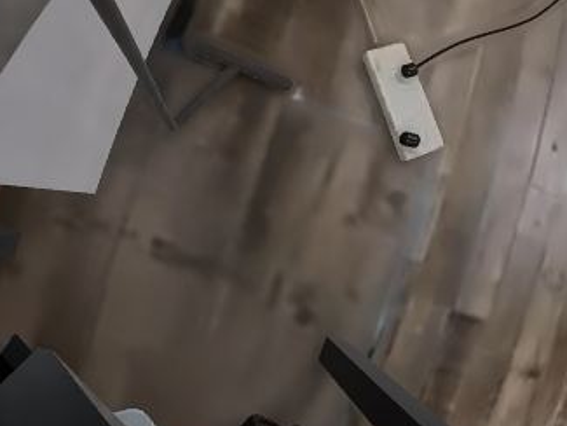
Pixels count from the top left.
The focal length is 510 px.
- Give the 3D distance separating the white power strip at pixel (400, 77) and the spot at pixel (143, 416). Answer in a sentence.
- My estimate is 880 millimeters.
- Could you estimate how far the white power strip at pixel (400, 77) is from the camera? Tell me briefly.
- About 940 millimeters from the camera.
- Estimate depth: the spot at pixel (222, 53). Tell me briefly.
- Maybe 886 millimeters.
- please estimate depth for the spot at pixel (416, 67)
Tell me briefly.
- About 919 millimeters from the camera.
